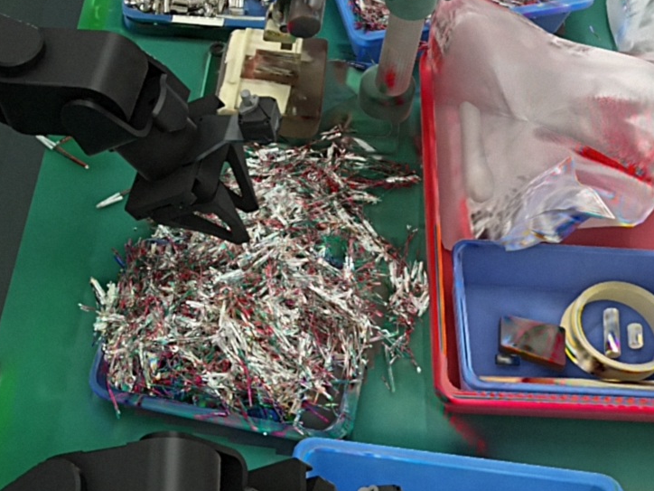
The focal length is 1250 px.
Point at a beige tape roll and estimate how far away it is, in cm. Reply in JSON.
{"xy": [575, 337], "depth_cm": 105.6}
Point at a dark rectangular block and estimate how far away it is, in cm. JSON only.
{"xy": [512, 335], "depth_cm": 106.3}
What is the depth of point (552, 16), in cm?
122.4
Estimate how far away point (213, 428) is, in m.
1.03
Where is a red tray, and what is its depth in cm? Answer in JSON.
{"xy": [643, 408], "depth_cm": 98.0}
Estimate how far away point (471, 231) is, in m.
1.10
